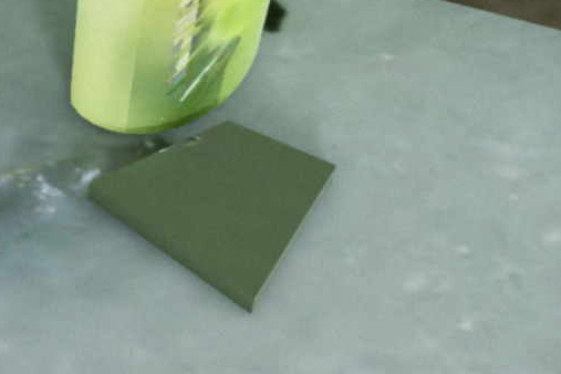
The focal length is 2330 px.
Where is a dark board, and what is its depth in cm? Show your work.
Location: (251, 178)
Endpoints: (153, 153), (295, 241)
Size in the image = √((295 - 153)² + (241 - 153)²) = 167 px
True size ≈ 16.7 cm
Distance from the camera = focal length × true size / size in the image = 2330 × 16.7 / 167 = 233.0 cm
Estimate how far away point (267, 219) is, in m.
2.27
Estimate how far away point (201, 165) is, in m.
2.31
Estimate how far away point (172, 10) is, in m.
2.23
